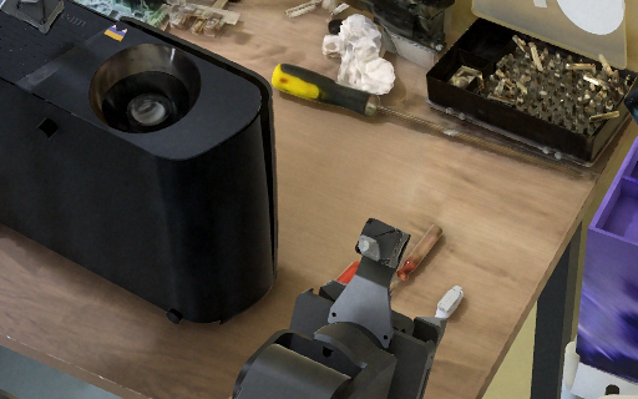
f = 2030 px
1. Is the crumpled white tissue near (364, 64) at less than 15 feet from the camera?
yes
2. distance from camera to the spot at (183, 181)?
5.1 feet
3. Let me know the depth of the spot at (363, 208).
5.9 feet
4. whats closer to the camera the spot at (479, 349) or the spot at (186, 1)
the spot at (479, 349)
